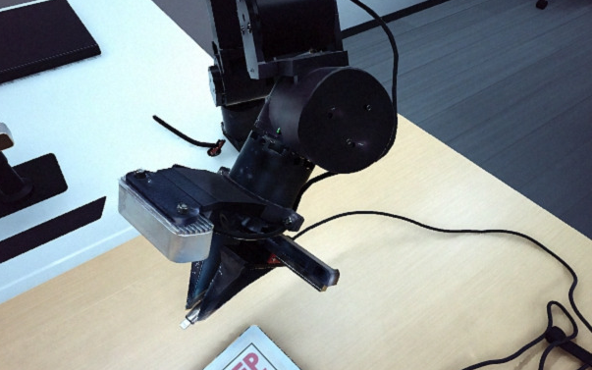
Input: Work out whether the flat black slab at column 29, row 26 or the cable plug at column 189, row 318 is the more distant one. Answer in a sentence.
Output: The more distant is the flat black slab.
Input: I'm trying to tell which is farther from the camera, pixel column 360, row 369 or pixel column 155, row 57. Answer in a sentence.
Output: Pixel column 155, row 57 sits farther back.
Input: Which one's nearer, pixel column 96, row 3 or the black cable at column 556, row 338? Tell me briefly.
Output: Closer: the black cable at column 556, row 338
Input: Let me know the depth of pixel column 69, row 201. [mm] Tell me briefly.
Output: About 507 millimetres.
